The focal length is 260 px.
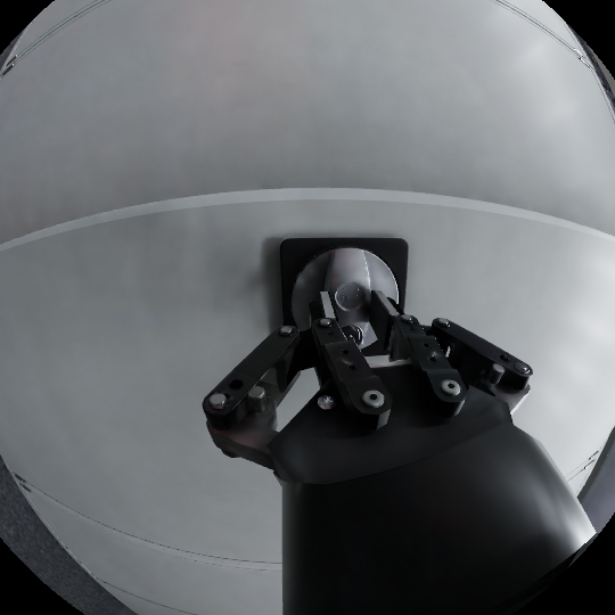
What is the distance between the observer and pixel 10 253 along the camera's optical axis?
15.0 cm

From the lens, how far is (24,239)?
148 mm

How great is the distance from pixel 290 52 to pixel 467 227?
0.317m

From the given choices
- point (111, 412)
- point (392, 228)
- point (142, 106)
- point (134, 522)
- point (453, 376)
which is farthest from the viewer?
point (134, 522)

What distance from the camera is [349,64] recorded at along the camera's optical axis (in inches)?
9.40

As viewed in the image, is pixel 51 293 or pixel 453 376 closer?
pixel 453 376

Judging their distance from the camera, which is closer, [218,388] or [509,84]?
[218,388]

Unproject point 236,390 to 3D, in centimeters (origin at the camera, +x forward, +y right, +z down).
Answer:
(8.3, -2.4, 2.8)

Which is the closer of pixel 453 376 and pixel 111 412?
pixel 453 376

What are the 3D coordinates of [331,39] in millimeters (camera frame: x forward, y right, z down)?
(230, 39, -372)

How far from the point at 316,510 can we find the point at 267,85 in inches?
14.70

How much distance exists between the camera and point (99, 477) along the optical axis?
261mm

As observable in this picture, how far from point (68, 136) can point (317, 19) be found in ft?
1.401

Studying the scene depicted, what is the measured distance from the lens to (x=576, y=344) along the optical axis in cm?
21.6

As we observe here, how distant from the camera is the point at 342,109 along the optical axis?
0.250 meters

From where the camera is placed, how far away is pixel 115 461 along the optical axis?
0.794 feet

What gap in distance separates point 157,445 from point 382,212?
0.307 m

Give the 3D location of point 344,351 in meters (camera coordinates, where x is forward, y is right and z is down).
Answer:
(0.096, 0.014, 0.016)

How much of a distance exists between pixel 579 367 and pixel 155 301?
1.704 ft

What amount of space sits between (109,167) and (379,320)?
37.1 cm

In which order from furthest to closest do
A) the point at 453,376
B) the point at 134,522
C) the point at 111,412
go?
the point at 134,522
the point at 111,412
the point at 453,376

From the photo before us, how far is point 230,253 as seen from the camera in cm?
16.8

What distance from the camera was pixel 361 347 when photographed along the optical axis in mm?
187
